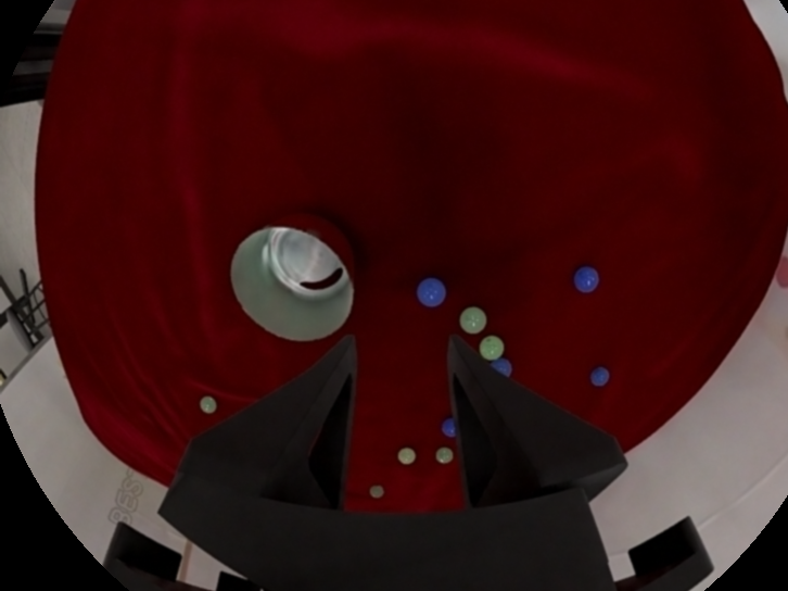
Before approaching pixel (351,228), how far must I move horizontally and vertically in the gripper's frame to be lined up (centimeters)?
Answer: The gripper should go 2.3cm left and 3.3cm up.
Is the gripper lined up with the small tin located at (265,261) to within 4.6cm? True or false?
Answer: false
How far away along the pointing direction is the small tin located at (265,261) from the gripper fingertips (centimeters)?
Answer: It's 3.7cm.
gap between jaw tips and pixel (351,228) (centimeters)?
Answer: Something like 5.8cm.
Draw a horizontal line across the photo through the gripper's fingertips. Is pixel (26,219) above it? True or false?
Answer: True.
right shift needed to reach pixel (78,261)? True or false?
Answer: false
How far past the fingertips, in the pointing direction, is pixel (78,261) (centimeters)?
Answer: Still 4.1cm.
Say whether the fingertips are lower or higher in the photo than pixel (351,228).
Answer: In the photo, the fingertips appear lower than pixel (351,228).
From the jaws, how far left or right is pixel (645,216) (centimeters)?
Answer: 13.8cm right or so.
